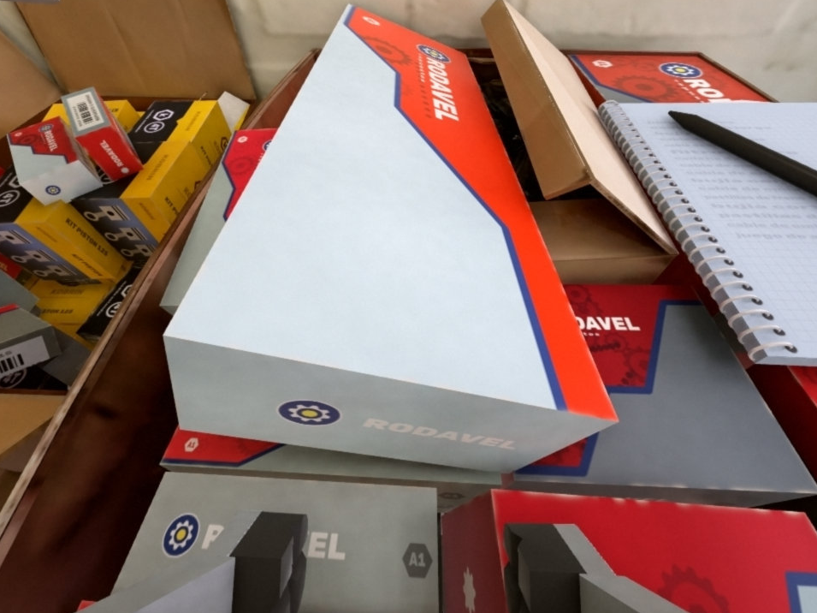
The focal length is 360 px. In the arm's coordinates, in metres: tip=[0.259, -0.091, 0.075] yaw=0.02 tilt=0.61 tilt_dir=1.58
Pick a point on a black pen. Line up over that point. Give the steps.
Black pen: at (779, 167)
Where the gripper would land: (402, 562)
Error right in the picture ≈ 0.209 m
Error up in the picture ≈ 0.177 m
Picture right, in the arm's axes = (cos(yaw), sin(yaw)) = (cos(0.02), sin(0.02)) = (1.000, 0.020)
Picture up, in the arm's axes = (-sin(yaw), cos(yaw)) = (-0.020, 1.000)
Move = error right · picture right + error up · picture up = 0.209 · (1.000, 0.020) + 0.177 · (-0.020, 1.000) = (0.205, 0.181) m
Goal = tip + move = (0.259, -0.091) + (0.205, 0.181) = (0.464, 0.090) m
Distance to move = √(0.205² + 0.181²) = 0.273 m
Lined up to begin with (within 0.02 m)? 0.273 ≥ 0.02, so no
